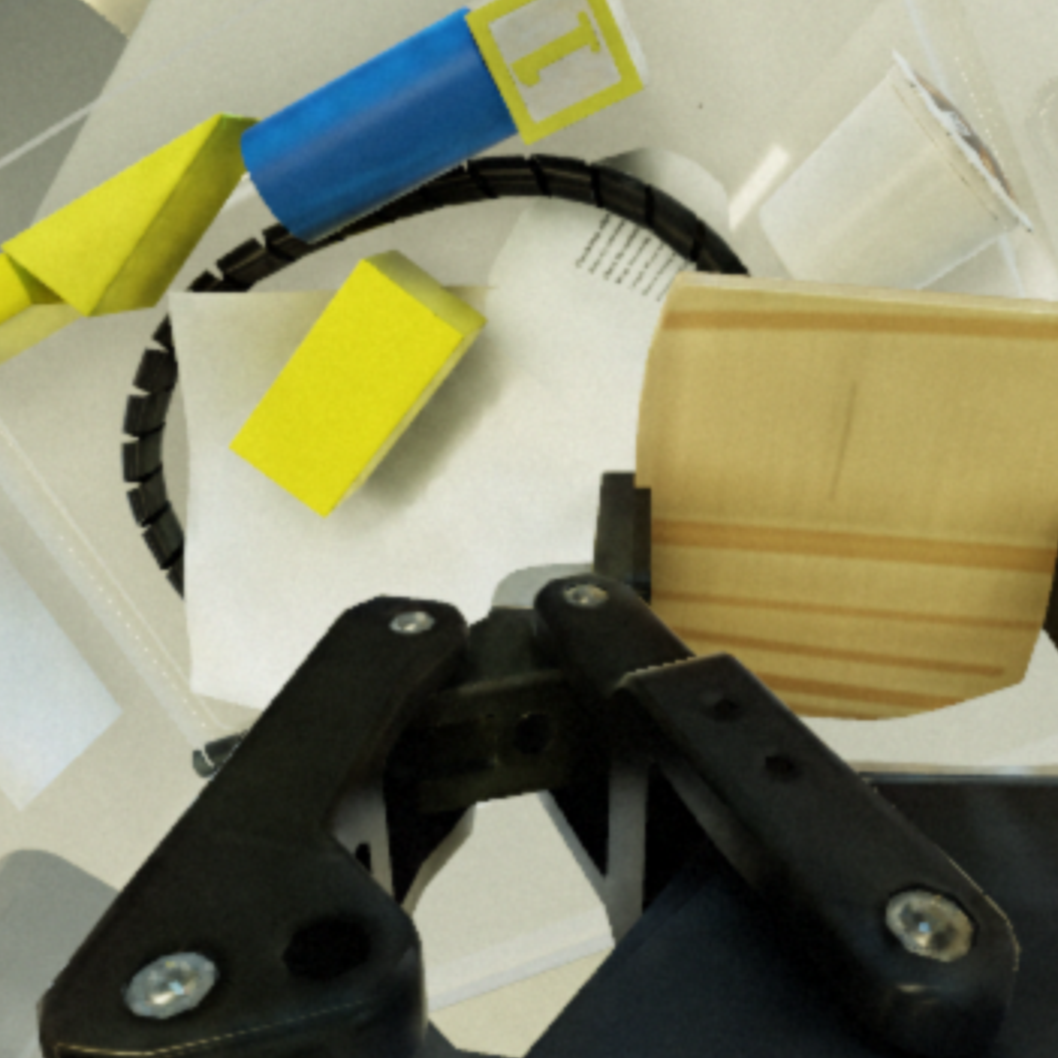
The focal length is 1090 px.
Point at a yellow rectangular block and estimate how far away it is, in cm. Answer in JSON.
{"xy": [372, 333], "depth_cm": 26.0}
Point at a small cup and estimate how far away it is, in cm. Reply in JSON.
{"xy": [899, 176], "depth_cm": 22.7}
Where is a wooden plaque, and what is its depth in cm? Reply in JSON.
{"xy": [908, 556], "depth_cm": 15.9}
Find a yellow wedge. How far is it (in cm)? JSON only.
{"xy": [113, 245], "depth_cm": 25.3}
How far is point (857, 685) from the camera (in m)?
0.17
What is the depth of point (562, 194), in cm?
26.2
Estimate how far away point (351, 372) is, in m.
0.26
